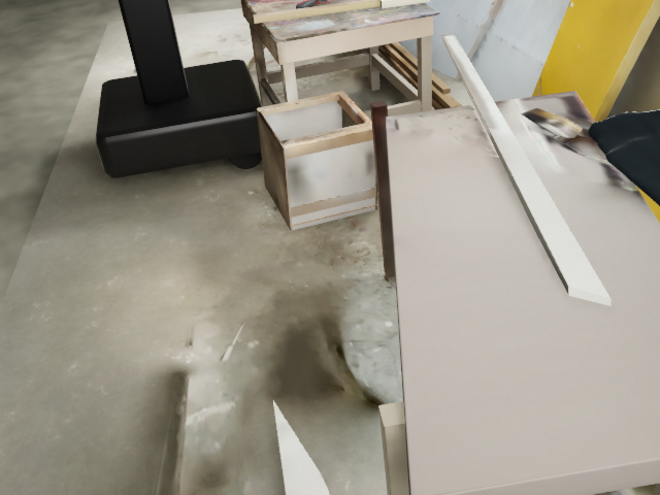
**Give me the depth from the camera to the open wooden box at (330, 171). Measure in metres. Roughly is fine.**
2.2 meters

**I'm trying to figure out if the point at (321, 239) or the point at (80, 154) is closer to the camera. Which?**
the point at (321, 239)

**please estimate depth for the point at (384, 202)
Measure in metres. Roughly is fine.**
1.9 meters

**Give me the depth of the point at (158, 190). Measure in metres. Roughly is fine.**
2.6 meters

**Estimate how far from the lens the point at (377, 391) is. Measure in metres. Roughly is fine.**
1.7 meters

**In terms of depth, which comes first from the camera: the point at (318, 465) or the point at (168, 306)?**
the point at (318, 465)

